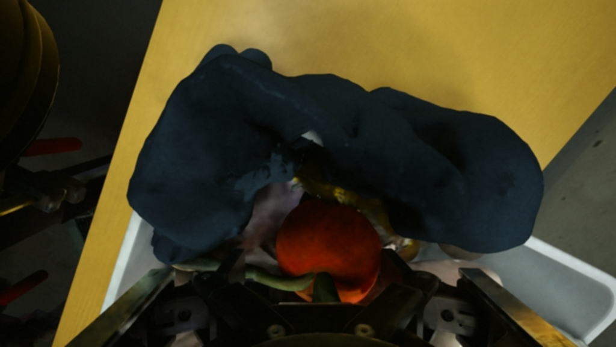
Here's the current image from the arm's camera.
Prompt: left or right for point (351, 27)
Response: Right

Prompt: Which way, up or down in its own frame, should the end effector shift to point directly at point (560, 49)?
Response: Up

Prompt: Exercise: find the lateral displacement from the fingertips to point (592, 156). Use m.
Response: Right: 0.296 m

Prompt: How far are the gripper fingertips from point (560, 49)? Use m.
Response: 0.323 m

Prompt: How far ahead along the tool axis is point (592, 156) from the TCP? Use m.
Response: 0.099 m

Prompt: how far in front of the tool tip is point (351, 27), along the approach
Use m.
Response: 0.097 m

